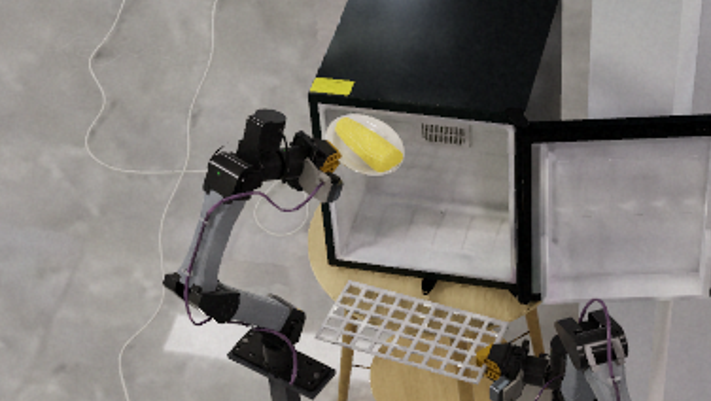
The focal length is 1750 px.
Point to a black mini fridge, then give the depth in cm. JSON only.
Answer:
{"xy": [456, 214], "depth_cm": 366.7}

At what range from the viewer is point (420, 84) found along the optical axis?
130.67 inches

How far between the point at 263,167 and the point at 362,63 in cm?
40.5

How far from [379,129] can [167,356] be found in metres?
1.41

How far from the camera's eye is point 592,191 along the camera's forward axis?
330.2cm

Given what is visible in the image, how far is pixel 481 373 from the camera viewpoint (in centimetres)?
339.3

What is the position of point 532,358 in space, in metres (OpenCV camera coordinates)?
(0.341, 0.305, 3.384)

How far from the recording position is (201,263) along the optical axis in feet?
10.03

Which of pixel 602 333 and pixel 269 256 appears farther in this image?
pixel 269 256

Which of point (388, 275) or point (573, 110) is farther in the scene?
point (573, 110)

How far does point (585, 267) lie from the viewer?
11.289ft

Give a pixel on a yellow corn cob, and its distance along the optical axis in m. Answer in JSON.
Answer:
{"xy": [369, 148], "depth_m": 3.178}

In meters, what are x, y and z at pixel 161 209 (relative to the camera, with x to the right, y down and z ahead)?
(-0.540, 0.023, 4.859)

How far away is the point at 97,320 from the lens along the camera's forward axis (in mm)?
4565

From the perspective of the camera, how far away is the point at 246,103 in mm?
5167

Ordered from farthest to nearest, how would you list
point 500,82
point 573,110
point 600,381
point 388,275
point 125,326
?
1. point 573,110
2. point 125,326
3. point 388,275
4. point 500,82
5. point 600,381

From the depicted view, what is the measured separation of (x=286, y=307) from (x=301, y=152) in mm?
355

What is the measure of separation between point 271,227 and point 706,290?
1661 millimetres

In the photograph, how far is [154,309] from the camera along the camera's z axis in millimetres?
4582
